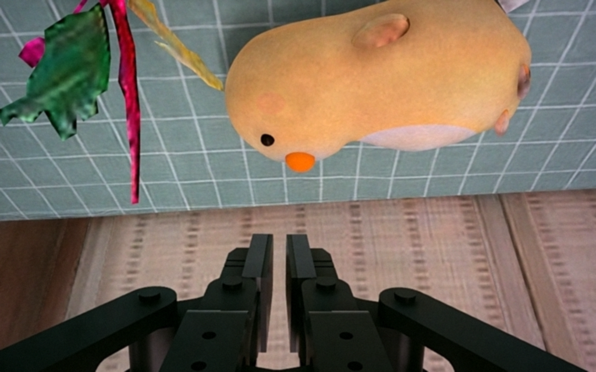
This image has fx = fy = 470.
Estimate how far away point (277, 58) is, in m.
0.30
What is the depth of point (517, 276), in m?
0.49
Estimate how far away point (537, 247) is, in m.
0.50
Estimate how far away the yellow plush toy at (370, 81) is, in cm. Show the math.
Real size ≈ 19.9 cm
Edges: (226, 107), (531, 53)
Size in the image = √((531 - 226)² + (107 - 53)²) = 310 px
Distance = focal length · real size / size in the image = 470 · 19.9 / 310 = 30.2 cm
